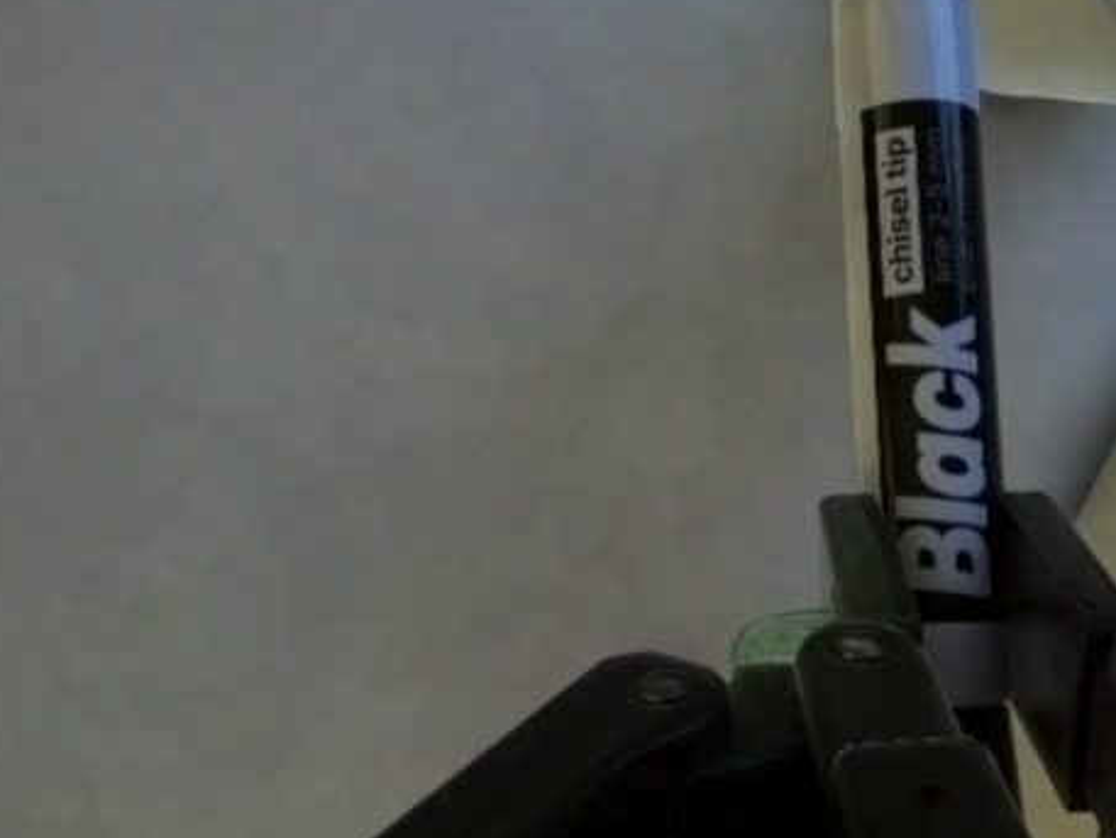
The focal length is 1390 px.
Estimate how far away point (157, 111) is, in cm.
27.5
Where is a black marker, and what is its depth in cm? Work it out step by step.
Position in the image: (934, 267)
Edges: (847, 337), (993, 329)
Apparent size = sqrt((993 - 847)^2 + (337 - 329)^2) = 146 px
Physical size: about 1.7 cm
Distance from the camera = focal length * physical size / apparent size = 1390 * 1.7 / 146 = 16.2 cm
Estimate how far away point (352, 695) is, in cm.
30.9
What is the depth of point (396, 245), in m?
0.289
